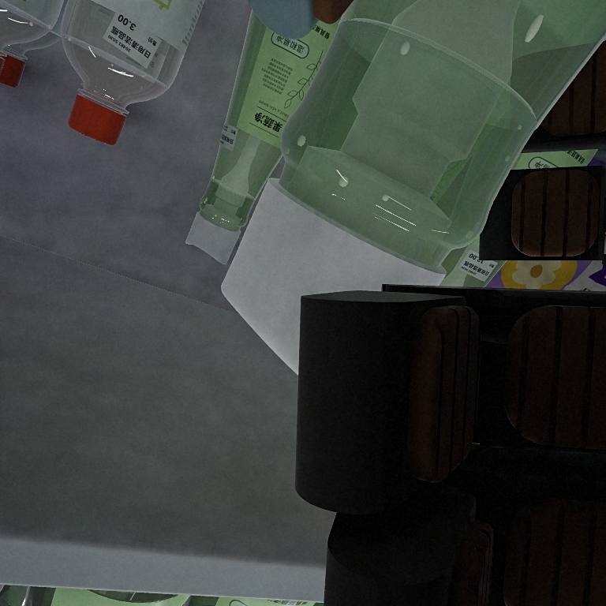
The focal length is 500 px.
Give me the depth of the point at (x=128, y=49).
around 28.1 cm

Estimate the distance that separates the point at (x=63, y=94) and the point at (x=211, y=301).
around 23.4 cm

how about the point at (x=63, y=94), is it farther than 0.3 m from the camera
yes

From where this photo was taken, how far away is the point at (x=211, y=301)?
around 53.3 cm

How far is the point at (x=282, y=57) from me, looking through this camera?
around 37.4 cm

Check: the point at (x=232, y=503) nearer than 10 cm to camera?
no

